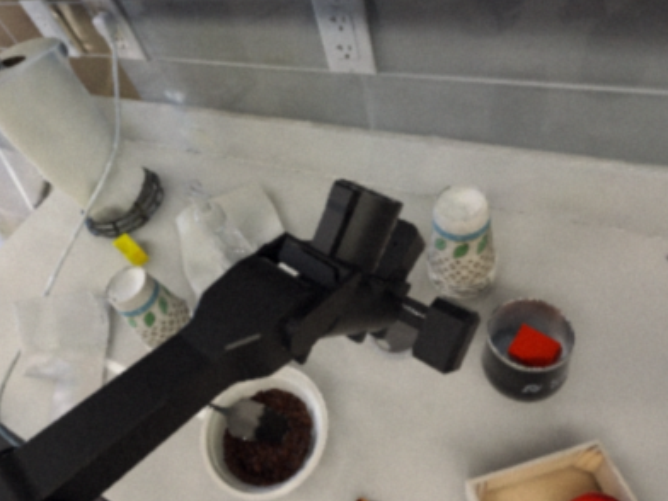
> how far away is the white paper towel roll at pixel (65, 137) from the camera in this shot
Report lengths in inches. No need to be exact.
Approx. 29 inches.
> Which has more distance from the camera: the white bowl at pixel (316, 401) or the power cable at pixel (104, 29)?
The power cable.
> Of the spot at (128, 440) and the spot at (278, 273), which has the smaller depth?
The spot at (128, 440).
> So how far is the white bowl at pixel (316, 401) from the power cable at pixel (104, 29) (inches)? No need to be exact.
Approx. 27 inches.
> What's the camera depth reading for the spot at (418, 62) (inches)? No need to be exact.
Approx. 24 inches.
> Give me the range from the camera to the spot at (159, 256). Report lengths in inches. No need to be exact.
Approx. 33 inches.
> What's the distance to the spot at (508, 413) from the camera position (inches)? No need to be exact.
Approx. 22 inches.
